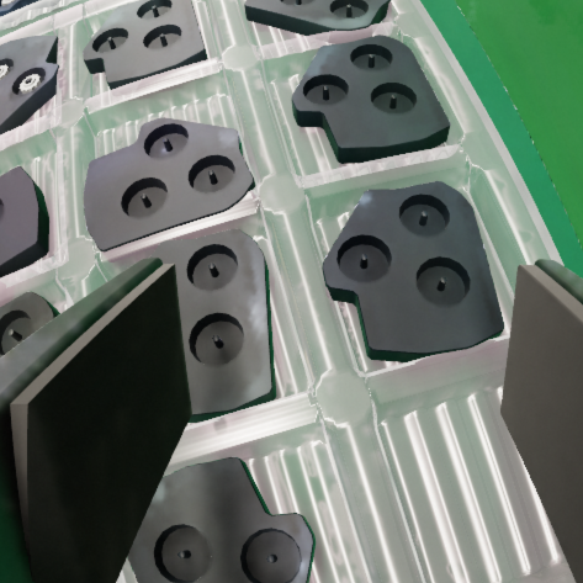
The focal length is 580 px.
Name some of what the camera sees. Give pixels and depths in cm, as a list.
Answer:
- black housing (403, 306): 13.5 cm

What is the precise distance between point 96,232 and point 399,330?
85 millimetres

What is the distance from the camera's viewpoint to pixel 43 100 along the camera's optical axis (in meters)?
0.19

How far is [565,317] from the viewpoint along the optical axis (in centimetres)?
6.8

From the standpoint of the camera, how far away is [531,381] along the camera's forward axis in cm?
8.1

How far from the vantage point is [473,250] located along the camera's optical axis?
5.50 inches

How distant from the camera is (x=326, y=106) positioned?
0.537 ft

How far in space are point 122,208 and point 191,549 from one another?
0.09m

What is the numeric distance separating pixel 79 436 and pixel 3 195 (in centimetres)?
13.3

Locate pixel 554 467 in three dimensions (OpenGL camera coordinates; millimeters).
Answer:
(35, -22, -68)

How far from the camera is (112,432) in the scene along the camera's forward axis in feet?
0.22

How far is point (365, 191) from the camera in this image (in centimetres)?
14.9

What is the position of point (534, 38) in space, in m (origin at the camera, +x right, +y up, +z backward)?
(0.086, 0.099, -0.192)

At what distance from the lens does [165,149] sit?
0.549ft
